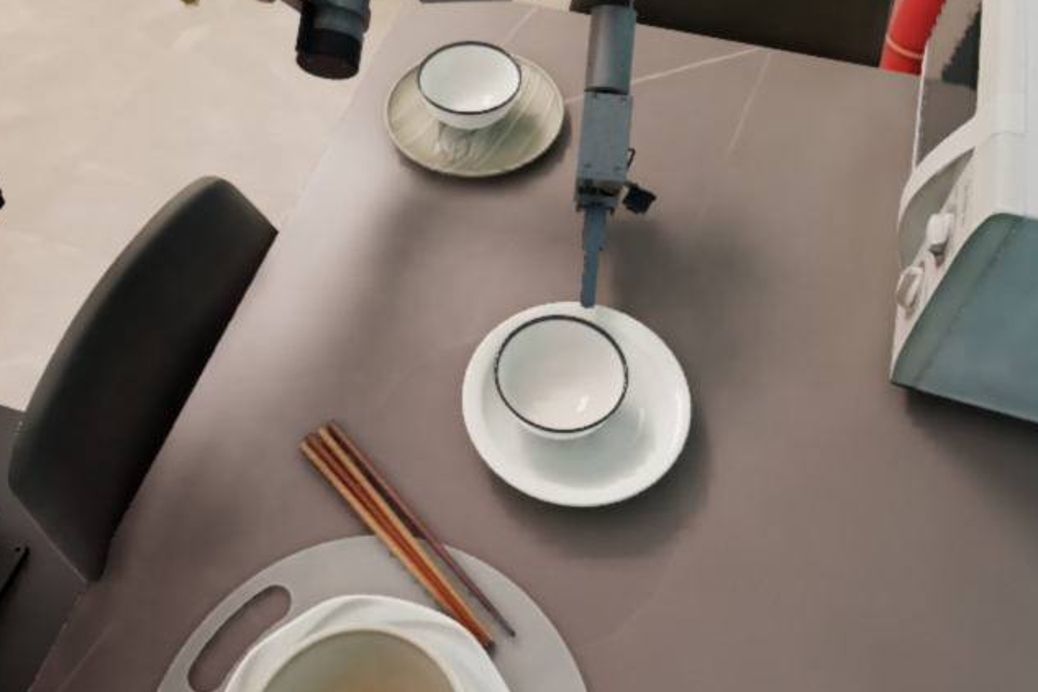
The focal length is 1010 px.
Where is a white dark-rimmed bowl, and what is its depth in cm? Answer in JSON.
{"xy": [586, 389], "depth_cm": 91.1}
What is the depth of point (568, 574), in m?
0.825
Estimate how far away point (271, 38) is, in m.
2.398
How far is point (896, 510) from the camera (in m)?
0.857
